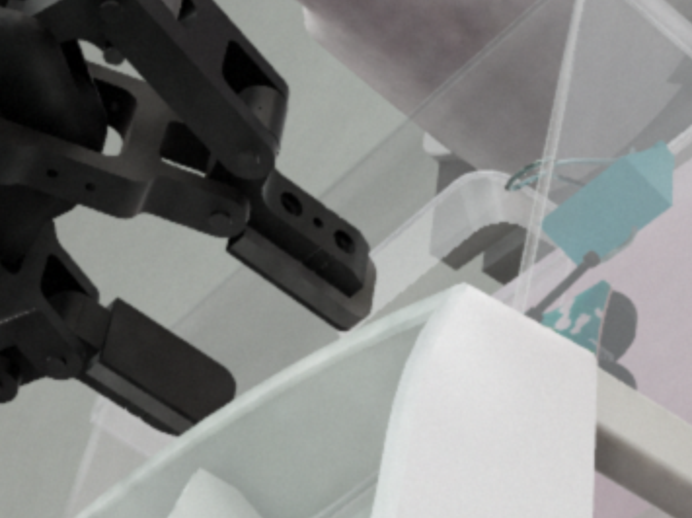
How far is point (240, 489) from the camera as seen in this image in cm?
59.0

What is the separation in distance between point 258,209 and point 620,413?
123 mm

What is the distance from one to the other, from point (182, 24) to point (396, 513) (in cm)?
16.4

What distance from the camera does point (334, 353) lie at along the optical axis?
558 millimetres

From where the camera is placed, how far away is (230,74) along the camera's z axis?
2.032ft

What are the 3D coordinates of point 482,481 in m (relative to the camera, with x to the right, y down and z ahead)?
(0.024, 0.040, 0.497)

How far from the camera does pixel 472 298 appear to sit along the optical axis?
0.52 metres

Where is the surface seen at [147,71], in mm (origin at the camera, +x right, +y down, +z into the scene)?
(-43, -40, 596)

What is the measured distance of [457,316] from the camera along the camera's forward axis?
1.697 ft

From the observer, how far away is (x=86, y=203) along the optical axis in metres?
0.62

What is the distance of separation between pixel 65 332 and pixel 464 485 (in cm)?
18.4

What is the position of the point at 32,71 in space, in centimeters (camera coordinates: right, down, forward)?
(-6.8, -4.1, 60.1)

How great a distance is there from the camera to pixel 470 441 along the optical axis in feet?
1.64

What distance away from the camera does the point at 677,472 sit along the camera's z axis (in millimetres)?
537

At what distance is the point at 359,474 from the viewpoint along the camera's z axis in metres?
0.57
